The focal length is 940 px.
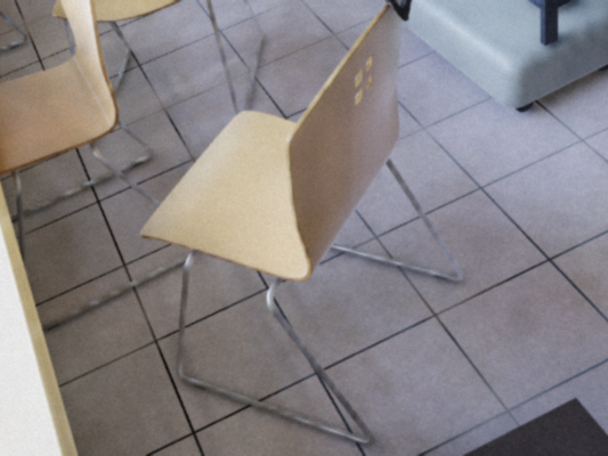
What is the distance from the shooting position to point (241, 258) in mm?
1757

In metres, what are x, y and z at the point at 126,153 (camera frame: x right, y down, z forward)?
(-0.537, -0.226, 2.815)

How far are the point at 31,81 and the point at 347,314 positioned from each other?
3.287 feet

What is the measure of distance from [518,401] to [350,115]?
0.757 m

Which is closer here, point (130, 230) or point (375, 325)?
point (375, 325)

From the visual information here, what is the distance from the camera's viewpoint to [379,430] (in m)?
1.944

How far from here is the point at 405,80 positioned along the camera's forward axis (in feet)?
9.100

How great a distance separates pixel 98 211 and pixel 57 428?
150.3cm

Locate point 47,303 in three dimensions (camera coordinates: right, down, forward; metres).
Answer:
(-0.668, 0.197, 2.423)

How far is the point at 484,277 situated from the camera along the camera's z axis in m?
2.175

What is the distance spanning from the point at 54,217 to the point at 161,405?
81.1cm

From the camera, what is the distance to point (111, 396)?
85.00 inches

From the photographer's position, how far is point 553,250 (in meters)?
2.189

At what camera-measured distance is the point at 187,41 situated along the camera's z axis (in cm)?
319.3

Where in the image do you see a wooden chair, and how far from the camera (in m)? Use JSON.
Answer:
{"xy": [267, 167], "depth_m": 1.920}

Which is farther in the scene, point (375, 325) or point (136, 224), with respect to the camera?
point (136, 224)

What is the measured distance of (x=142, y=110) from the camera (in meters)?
2.961

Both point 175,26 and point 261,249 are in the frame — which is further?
point 175,26
